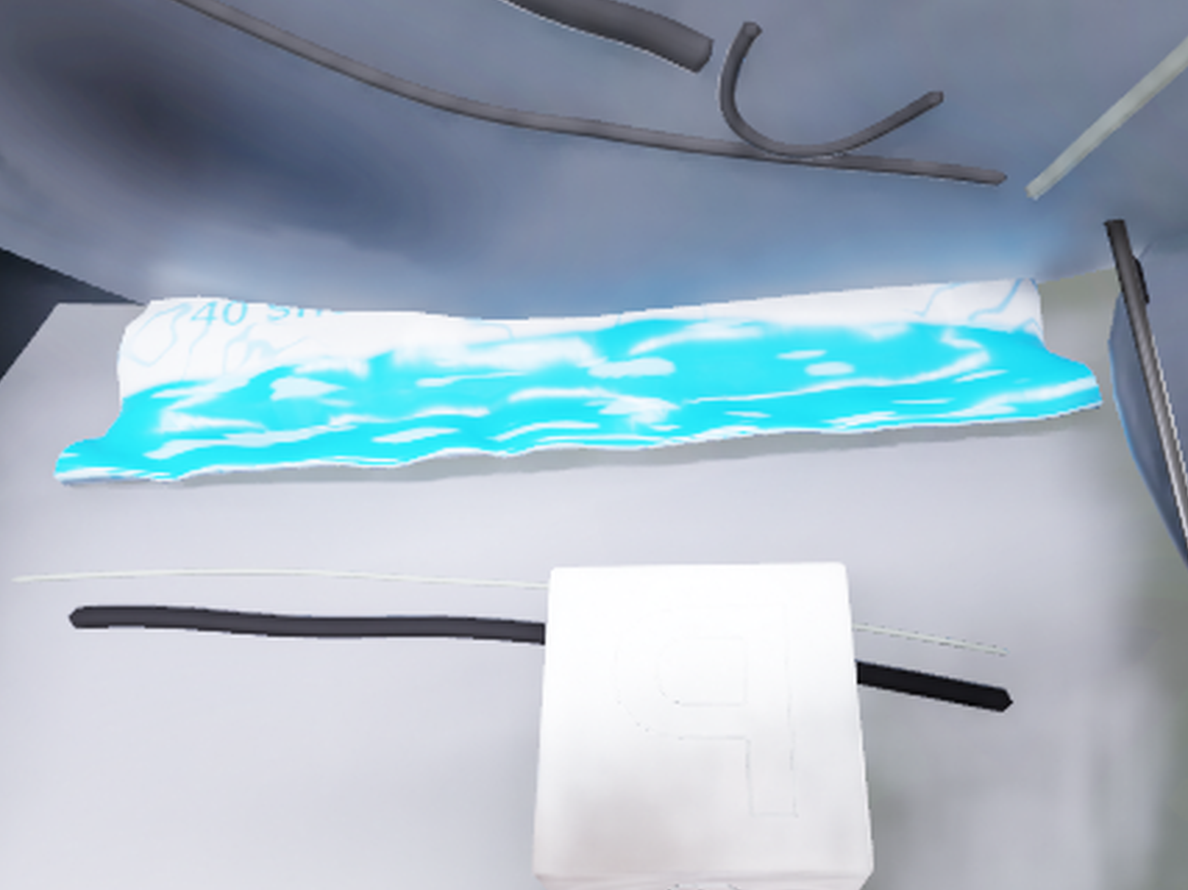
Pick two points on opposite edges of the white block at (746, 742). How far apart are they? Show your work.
Real size ≈ 5.2 cm
Endpoints: (539, 746), (861, 741)
Size in pixels = sqrt((861 - 539)^2 + (746 - 741)^2) = 322 px
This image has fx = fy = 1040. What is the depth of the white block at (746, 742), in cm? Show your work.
Distance = focal length * real size / size in pixels = 1040 * 5.2 / 322 = 16.8 cm
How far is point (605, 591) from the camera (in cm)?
18.2
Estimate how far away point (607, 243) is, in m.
0.196
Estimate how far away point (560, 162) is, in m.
0.177
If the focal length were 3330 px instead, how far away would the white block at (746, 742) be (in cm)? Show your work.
Distance = focal length * real size / size in pixels = 3330 * 5.2 / 322 = 53.8 cm
